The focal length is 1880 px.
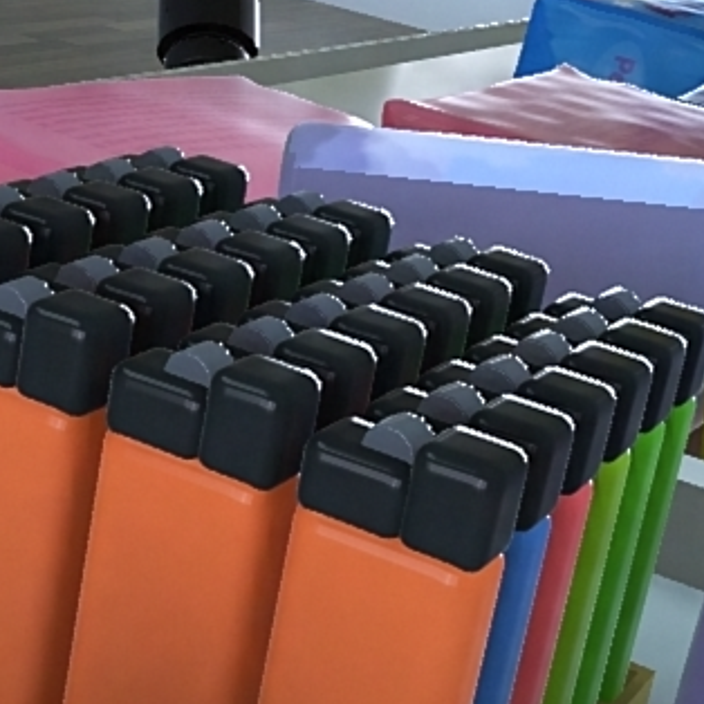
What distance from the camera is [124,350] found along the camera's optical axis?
0.199 m

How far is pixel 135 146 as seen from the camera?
0.395m

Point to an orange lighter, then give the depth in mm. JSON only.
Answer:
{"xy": [375, 593], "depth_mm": 183}

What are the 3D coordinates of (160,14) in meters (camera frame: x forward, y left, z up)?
(1.305, 0.134, 0.236)

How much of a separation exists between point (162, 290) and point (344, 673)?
47 millimetres

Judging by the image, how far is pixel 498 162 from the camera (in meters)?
0.317

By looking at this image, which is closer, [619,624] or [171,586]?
[171,586]

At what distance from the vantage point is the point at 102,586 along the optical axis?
0.650 feet

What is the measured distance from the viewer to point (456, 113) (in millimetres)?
513

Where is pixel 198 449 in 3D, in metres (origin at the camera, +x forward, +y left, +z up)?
(0.190, 0.016, -0.010)

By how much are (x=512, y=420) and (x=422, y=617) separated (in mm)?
22

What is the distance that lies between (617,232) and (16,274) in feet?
0.423

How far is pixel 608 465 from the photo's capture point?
8.35 inches

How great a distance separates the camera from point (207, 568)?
0.191 m

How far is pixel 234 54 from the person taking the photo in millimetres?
1281

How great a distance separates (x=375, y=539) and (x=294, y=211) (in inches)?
3.20

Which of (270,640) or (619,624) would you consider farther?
(619,624)
